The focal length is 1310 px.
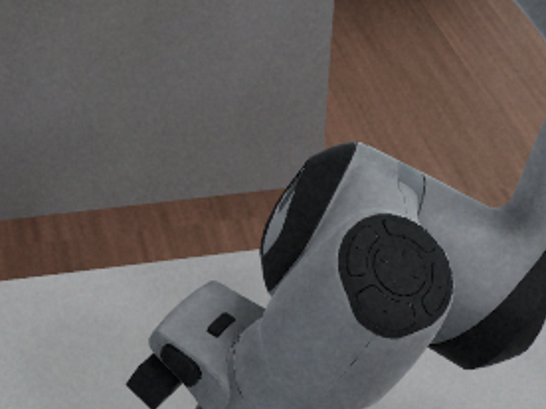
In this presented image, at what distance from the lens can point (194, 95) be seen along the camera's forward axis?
2426 mm

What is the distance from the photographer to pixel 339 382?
2.370ft

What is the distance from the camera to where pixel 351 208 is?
0.750 metres

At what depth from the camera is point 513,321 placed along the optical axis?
0.791m

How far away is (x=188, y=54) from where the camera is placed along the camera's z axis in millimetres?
2371

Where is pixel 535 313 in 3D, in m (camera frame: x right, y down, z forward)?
(0.159, 0.066, 0.794)

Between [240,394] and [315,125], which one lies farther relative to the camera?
[315,125]

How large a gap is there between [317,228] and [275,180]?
1.828 meters

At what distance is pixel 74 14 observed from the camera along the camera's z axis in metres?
2.270

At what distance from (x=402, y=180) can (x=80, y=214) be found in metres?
1.777

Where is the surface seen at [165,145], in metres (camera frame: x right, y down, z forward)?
(-0.203, -0.112, 2.476)

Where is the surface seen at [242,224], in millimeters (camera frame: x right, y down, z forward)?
(-59, 38, 2505)

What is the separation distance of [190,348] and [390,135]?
200.3cm

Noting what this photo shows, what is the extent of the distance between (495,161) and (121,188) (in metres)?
0.776

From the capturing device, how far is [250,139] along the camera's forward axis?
2514mm

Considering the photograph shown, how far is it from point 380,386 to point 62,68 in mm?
1689

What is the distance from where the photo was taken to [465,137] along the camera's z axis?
9.099ft

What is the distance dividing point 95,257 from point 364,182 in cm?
168.4

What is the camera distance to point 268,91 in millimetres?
2459
